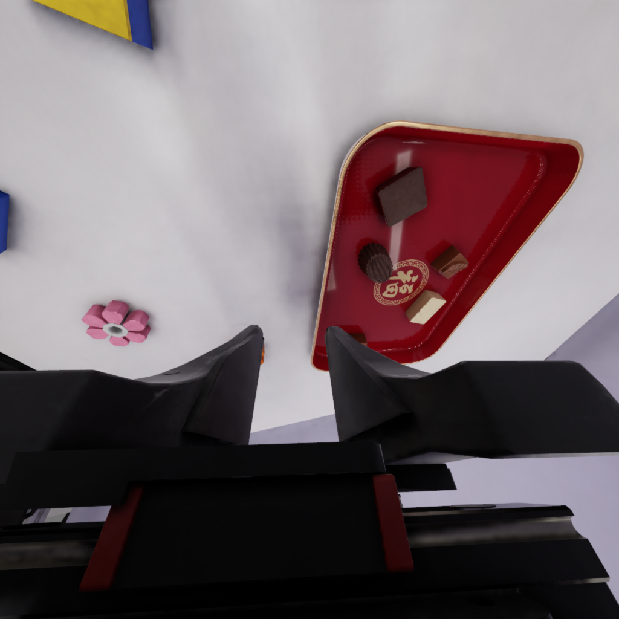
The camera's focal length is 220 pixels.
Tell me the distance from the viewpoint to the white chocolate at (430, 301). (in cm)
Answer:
22.4
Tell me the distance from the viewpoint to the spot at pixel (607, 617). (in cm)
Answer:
2.4
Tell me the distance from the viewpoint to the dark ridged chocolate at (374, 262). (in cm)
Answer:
17.6
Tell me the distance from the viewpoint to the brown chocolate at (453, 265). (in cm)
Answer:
19.3
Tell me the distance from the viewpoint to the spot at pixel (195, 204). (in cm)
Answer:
14.6
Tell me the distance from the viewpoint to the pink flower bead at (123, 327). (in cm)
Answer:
18.8
